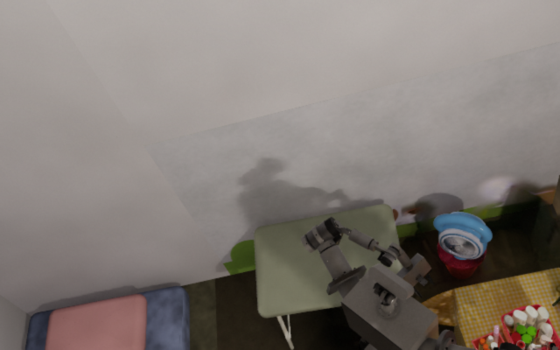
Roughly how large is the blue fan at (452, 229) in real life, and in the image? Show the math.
Real size: about 29.8 cm
Edges: (434, 219), (486, 248)
Size in pixels = sqrt((486 - 434)^2 + (248 - 219)^2) = 60 px
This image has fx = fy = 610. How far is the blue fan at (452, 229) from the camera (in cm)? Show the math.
Depth = focal length * real size / size in pixels = 610 * 29.8 / 60 = 303.0 cm
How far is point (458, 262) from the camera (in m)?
3.202
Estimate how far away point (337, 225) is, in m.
2.349
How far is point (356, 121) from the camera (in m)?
2.736
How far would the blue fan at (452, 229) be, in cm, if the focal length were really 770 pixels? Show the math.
Depth = focal length * real size / size in pixels = 770 * 29.8 / 60 = 382.4 cm
